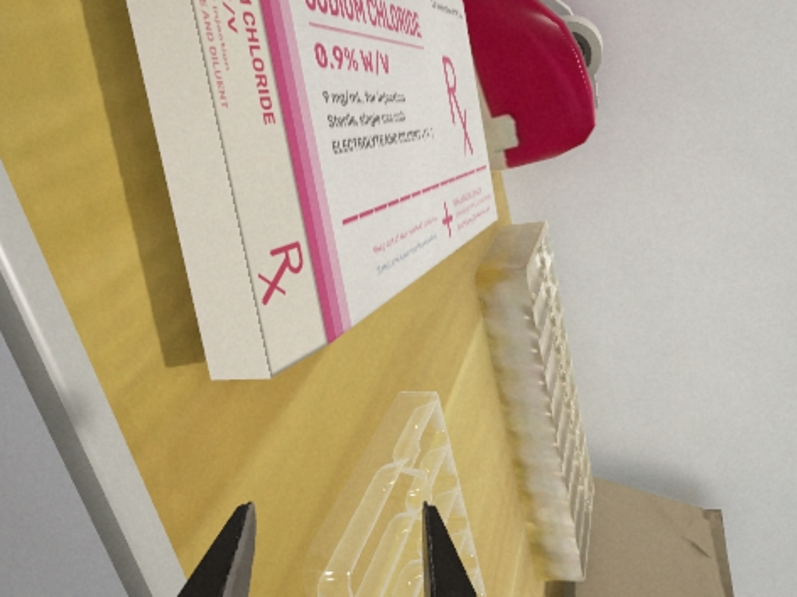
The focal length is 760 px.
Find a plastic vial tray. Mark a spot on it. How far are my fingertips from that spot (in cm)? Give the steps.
Where the fingertips would meet: pixel (338, 512), depth ~ 9.9 cm
Plastic vial tray: pixel (541, 444), depth ~ 43.5 cm
Forward = object depth - fingertip depth = 43.5 - 9.9 = 33.6 cm
Right of the fingertips ~ 9.5 cm
Down from the fingertips ~ 7.3 cm
Straight-line distance = sqrt(forward**2 + right**2 + down**2) = sqrt(33.6**2 + 9.5**2 + 7.3**2) = 35.7 cm
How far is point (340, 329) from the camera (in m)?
0.191
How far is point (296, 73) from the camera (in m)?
0.185
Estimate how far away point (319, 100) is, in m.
0.196
